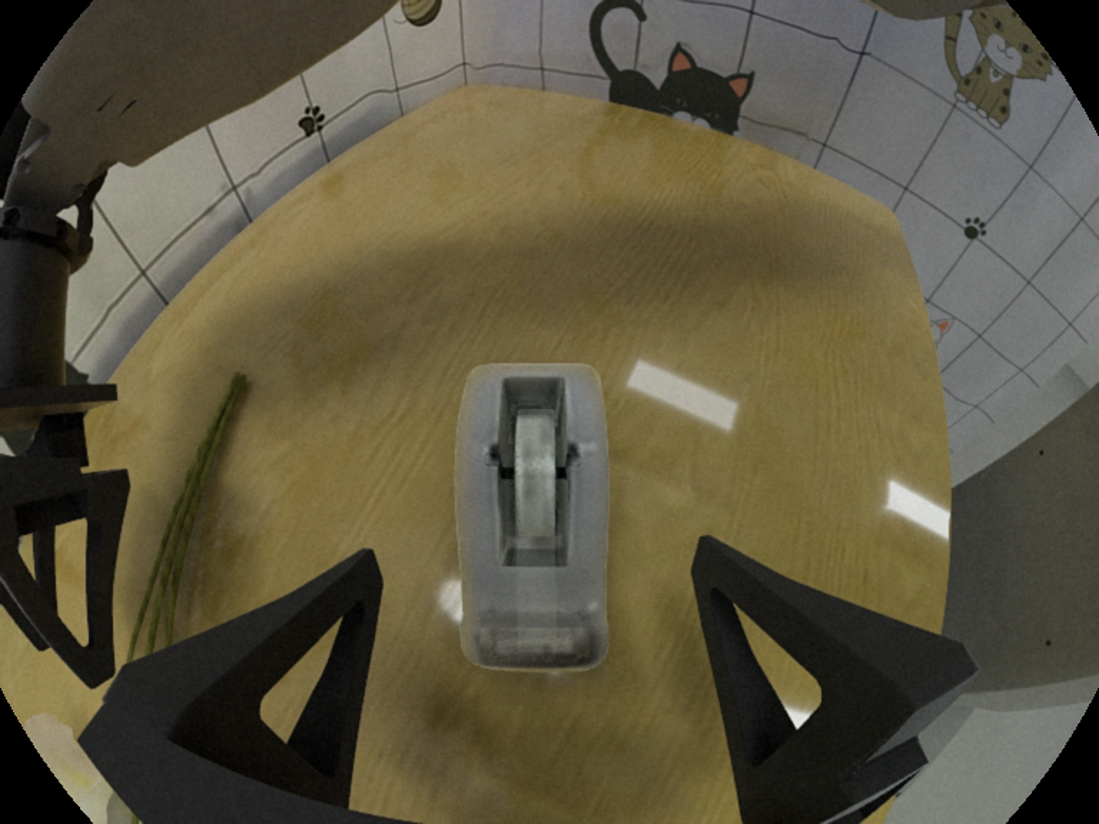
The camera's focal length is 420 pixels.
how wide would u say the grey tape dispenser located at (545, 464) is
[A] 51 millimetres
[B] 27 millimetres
A

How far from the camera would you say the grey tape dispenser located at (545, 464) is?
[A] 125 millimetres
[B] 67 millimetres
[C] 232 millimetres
A

